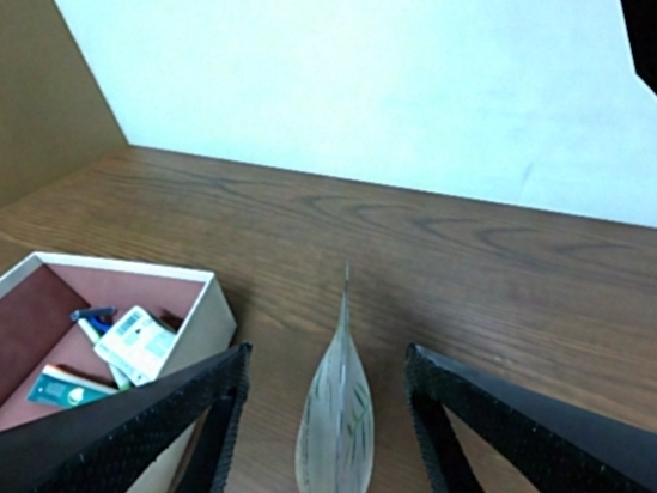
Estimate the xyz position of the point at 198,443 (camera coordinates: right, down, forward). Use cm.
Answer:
(-3.5, 5.3, 6.8)

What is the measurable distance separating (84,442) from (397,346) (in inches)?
11.46

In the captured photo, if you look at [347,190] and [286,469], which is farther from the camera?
[347,190]

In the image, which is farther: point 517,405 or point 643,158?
point 643,158

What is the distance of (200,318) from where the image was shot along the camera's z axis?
0.221 metres

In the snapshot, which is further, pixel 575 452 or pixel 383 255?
pixel 383 255

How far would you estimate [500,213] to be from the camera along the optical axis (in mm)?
470

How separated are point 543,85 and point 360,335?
16.05 inches

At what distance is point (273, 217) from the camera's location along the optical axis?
0.455 meters

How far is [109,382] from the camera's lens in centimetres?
25.0

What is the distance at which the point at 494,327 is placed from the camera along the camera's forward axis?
30.8 centimetres

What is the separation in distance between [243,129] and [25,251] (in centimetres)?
40.9

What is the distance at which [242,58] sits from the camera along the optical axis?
46.8 centimetres

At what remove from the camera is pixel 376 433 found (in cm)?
22.7

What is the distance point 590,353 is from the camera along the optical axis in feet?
0.944

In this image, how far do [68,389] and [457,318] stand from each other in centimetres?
39.7

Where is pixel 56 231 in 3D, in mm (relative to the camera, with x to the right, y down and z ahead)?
(-444, -22, 420)

